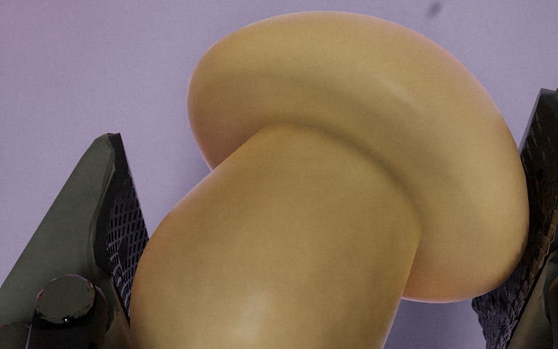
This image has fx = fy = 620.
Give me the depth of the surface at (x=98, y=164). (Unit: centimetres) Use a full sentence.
Relative to the camera, the surface at (x=98, y=164) sits at a depth of 11.5 cm.
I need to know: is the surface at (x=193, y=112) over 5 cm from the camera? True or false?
True
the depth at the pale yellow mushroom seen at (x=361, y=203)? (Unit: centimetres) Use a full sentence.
From where the picture was taken, the pale yellow mushroom seen at (x=361, y=203) is about 9.3 cm away.
